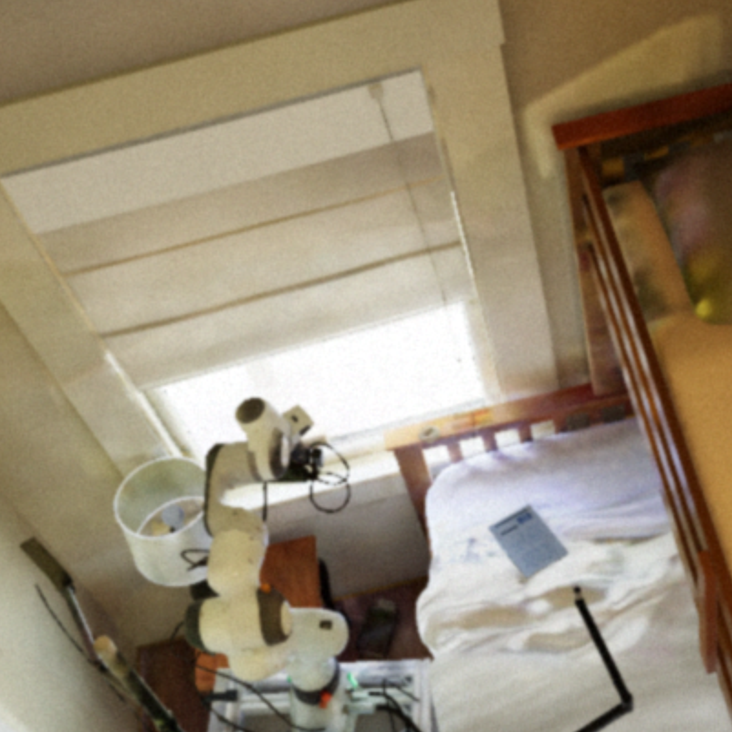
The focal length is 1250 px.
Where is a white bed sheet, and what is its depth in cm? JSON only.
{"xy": [606, 457], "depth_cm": 332.1}
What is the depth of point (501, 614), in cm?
306.5
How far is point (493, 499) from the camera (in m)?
3.309
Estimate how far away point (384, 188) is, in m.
2.742
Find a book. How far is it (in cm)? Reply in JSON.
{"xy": [515, 539], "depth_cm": 318.4}
